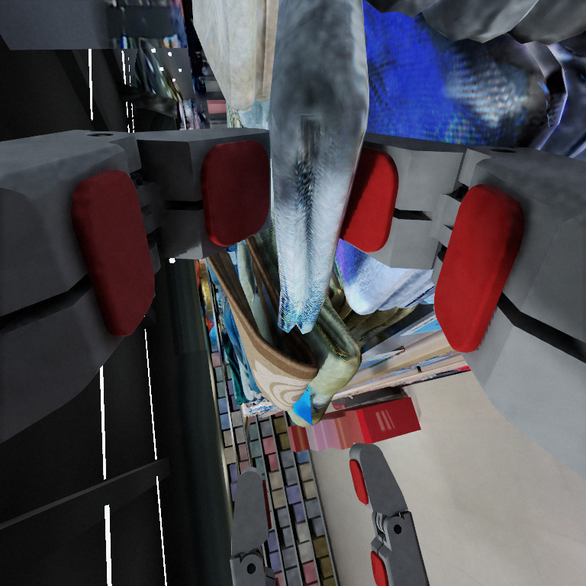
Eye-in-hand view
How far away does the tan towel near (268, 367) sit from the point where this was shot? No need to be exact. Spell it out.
ten inches
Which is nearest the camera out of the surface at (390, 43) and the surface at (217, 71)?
the surface at (390, 43)
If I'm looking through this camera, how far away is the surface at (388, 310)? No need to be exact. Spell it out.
ten inches
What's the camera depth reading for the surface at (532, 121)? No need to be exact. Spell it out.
three inches
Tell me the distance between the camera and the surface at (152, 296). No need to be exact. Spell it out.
three inches
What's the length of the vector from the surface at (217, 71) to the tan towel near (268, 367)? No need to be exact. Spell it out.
ten inches
